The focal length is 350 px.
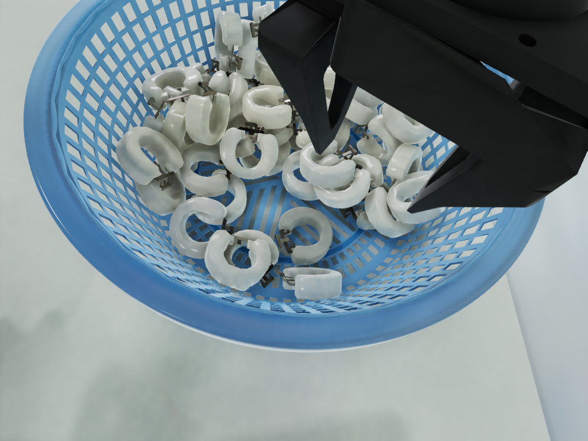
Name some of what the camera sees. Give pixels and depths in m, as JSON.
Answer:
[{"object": "blue plastic basket", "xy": [67, 42], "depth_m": 0.186}, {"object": "white float", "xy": [305, 215], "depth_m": 0.249}]

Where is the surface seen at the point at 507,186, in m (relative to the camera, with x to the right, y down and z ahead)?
(0.058, -0.009, 0.093)

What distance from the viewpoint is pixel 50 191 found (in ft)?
0.483

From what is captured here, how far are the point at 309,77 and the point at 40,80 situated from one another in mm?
145

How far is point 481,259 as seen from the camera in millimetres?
156

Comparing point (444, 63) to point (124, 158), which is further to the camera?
point (124, 158)

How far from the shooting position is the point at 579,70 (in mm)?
69

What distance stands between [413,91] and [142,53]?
8.44 inches

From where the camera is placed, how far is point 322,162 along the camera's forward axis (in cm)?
25.3

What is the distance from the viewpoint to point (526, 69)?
2.84 inches

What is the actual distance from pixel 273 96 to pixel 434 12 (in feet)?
0.673

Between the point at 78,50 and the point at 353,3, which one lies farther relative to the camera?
the point at 78,50

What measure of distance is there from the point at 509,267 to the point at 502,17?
11.6cm

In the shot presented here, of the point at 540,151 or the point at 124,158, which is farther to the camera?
the point at 124,158

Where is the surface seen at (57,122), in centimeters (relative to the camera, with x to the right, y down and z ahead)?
(-11.4, -4.7, 16.6)

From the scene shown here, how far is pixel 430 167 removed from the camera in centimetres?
26.8

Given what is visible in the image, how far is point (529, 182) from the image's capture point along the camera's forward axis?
0.089 m

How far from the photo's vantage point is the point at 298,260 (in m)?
0.238
